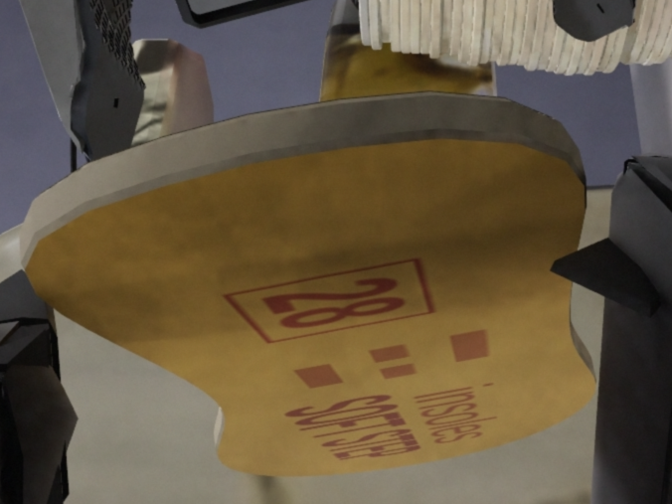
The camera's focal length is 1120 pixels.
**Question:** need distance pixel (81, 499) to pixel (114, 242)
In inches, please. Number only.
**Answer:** 10.5

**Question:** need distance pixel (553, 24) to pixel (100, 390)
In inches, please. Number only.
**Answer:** 10.3

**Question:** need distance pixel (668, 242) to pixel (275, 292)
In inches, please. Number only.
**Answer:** 1.8

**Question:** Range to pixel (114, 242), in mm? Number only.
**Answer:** 102

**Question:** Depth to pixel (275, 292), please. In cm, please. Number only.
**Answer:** 12.4

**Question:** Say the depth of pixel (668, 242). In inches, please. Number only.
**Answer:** 3.7

